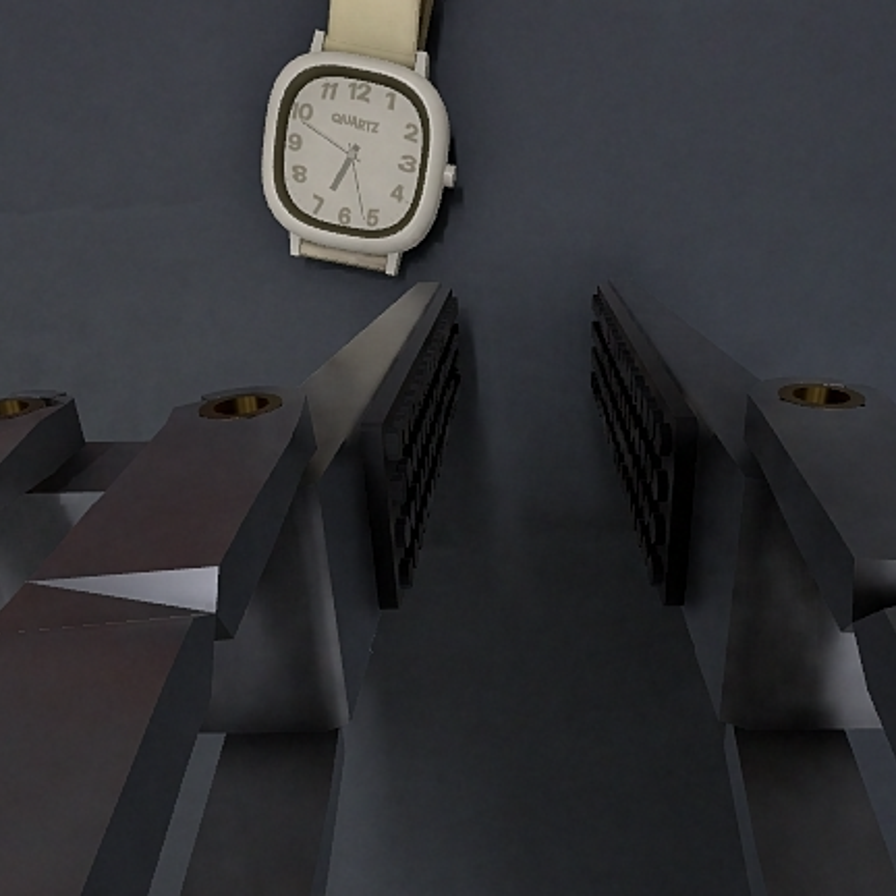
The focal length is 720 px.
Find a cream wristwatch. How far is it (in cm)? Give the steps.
Pixel: (357, 117)
Edge pixels: (263, 137), (450, 137)
Apparent size = 450 − 263 = 187 px
True size ≈ 3.5 cm
Depth = focal length × true size / apparent size = 720 × 3.5 / 187 = 13.5 cm
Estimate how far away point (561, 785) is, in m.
0.154
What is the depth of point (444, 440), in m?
0.107
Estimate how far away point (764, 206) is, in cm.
14.9
